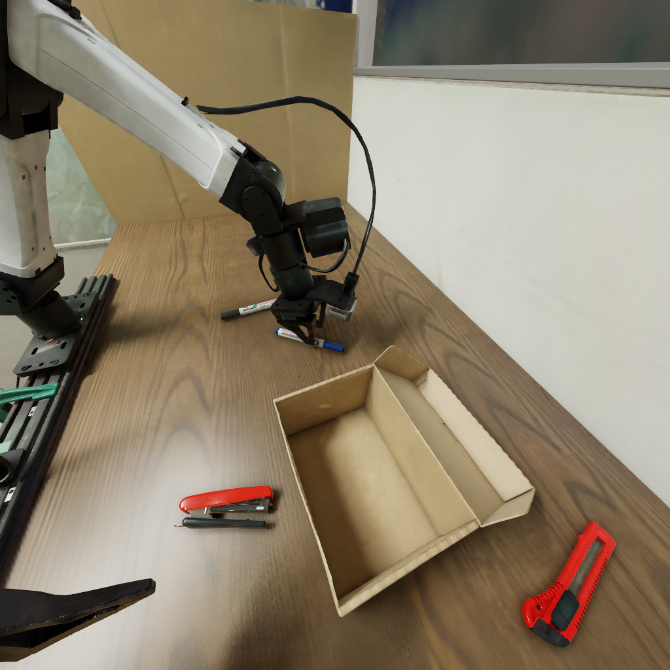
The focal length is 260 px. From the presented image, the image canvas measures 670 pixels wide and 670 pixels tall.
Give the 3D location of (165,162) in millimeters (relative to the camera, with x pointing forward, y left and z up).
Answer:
(784, 512, 520)

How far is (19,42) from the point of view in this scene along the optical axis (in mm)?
210

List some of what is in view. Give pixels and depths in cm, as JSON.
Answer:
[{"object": "cardboard box", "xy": [383, 460], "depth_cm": 35.5}, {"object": "red box cutter", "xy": [595, 553], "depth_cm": 28.7}]

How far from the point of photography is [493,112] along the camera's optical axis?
1.389 ft

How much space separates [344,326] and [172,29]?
831mm

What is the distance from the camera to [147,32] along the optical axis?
61.5 cm

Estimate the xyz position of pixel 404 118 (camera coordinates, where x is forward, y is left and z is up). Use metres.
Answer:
(0.626, -0.166, 0.521)

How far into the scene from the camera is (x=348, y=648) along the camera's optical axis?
0.241 metres

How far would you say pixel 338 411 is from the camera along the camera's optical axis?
389 mm

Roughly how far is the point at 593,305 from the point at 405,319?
288 mm

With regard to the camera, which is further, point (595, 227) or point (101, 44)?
point (595, 227)

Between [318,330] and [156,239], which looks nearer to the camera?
[318,330]

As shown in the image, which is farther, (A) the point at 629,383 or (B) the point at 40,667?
(A) the point at 629,383

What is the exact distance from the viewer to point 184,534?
296 mm

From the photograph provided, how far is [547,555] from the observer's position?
11.44 inches

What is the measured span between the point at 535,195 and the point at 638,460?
0.394 m

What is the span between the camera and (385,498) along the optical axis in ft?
1.061

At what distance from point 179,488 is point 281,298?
0.296 metres
